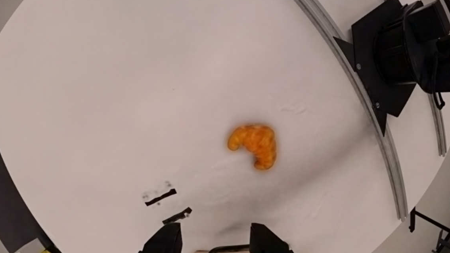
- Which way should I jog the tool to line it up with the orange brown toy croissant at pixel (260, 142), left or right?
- From what I can see, right.
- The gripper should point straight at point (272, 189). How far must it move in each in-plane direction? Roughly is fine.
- The move is 8cm right and 0cm up.
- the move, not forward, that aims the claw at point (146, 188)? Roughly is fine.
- 9cm left and 0cm up should do it.
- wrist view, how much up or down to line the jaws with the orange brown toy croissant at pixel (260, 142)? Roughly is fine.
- Jog 7cm up.
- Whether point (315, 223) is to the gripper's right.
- yes
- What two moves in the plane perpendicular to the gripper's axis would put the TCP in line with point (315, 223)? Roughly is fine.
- You'd move 16cm right and 7cm down.
